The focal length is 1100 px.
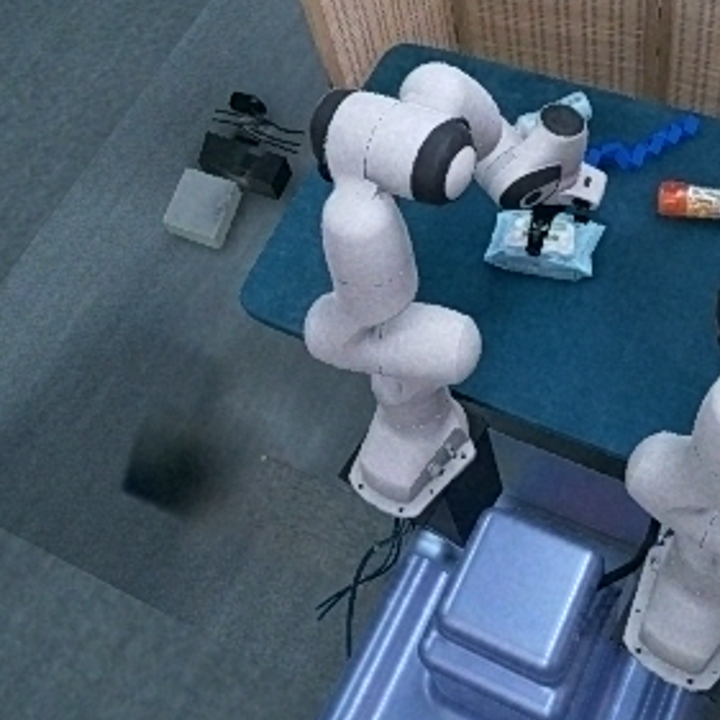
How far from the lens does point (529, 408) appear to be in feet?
6.008

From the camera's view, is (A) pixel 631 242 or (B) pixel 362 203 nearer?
(B) pixel 362 203

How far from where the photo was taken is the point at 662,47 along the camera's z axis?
2.454 meters

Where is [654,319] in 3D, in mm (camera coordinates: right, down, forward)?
(505, -71, 1857)

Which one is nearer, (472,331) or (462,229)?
(472,331)

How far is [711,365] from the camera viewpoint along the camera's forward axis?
179.9 cm

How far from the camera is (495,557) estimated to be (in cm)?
170.2

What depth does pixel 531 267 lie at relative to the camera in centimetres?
193.0

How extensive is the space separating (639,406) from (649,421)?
3.1 cm

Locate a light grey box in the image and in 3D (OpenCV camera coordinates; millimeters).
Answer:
(203, 198), at (-436, -453, 3052)

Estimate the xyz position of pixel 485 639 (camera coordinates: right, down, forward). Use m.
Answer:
(0.187, 0.410, 1.658)

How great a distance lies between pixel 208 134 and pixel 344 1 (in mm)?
1088

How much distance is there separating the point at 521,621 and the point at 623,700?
41.4cm

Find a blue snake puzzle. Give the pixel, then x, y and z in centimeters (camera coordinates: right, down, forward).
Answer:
(641,155), at (52.2, -37.9, 198.2)

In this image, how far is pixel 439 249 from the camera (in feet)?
6.585

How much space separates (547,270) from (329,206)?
27.70 inches

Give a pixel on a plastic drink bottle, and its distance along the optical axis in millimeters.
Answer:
(705, 201), 1878 millimeters

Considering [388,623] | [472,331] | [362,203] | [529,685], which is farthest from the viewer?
[388,623]

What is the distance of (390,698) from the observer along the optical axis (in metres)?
2.024

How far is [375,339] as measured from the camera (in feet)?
4.951
